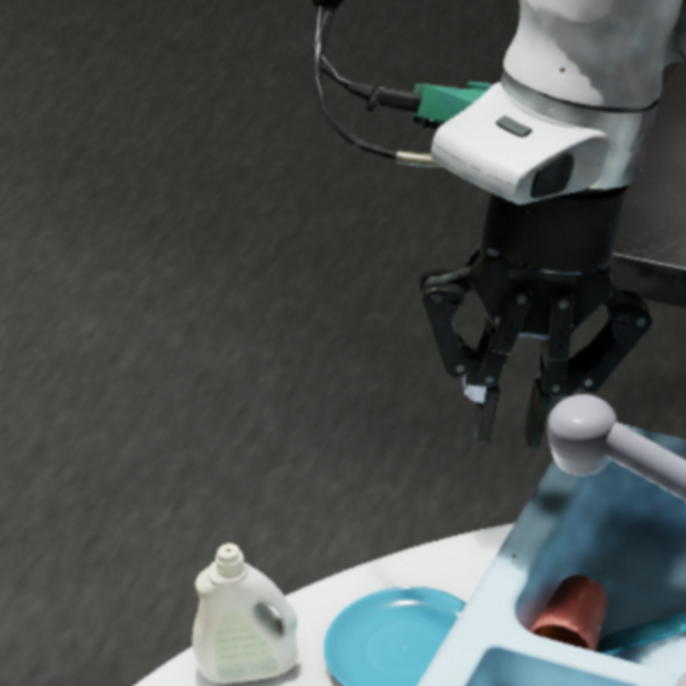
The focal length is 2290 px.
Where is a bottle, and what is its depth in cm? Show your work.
Pixel: (267, 645)
Edge pixels: (196, 613), (296, 613)
Size in the image = 296 - 196 = 100 px
Physical size ~ 6.0 cm
Distance from the camera = focal length * physical size / size in the image = 2290 * 6.0 / 100 = 137.4 cm
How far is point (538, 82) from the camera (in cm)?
121.0
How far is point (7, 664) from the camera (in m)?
2.894
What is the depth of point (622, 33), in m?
1.191
